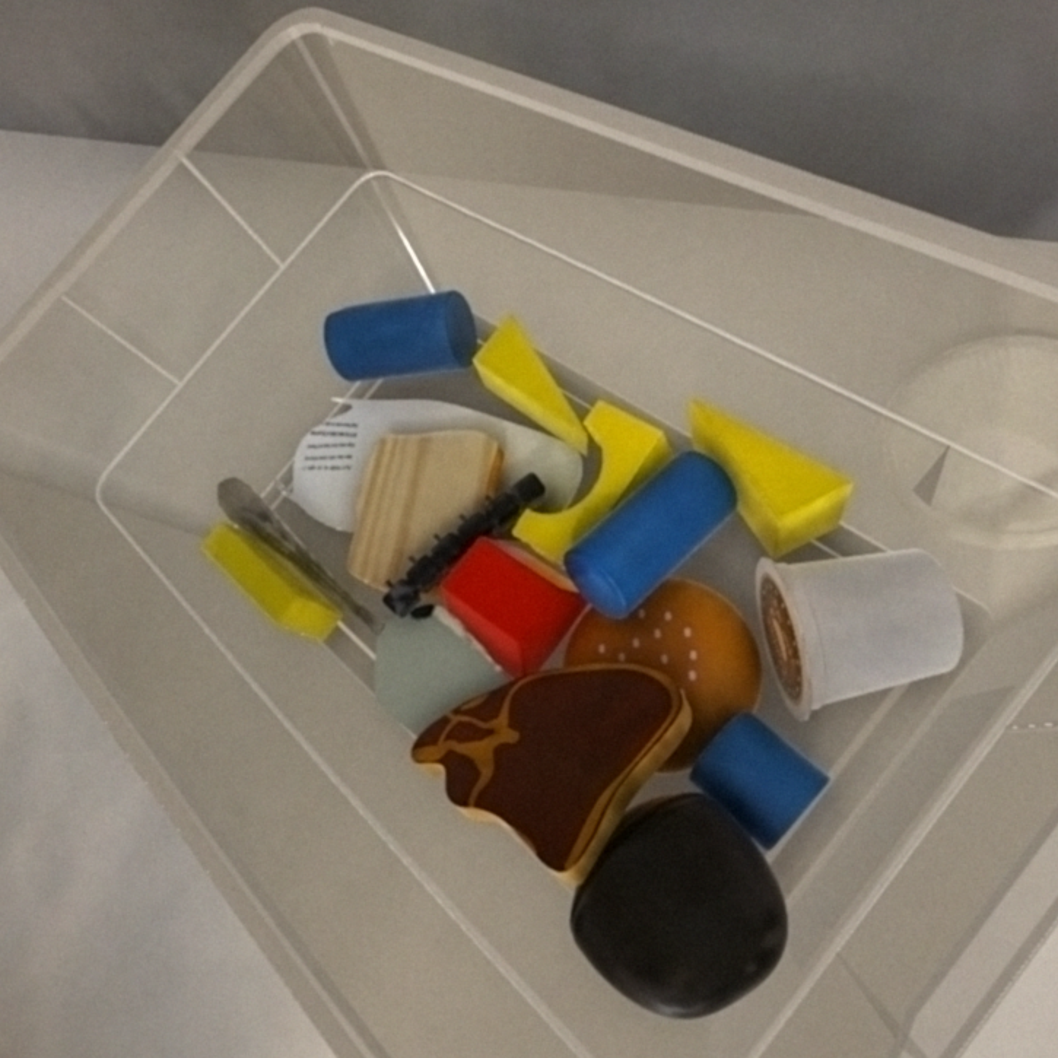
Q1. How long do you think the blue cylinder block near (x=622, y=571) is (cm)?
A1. 6.3 cm

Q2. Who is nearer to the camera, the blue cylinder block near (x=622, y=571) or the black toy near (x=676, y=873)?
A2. The black toy

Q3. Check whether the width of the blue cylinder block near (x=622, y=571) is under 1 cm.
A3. No

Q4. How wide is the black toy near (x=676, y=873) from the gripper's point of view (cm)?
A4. 5.2 cm

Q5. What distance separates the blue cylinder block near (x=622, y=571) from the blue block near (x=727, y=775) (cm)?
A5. 6.8 cm

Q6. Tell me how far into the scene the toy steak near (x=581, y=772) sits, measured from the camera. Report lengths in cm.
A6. 19.6 cm

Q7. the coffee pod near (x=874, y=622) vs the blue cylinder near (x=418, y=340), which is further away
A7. The blue cylinder

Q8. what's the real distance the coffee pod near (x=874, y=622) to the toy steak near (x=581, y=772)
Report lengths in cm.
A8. 9.0 cm

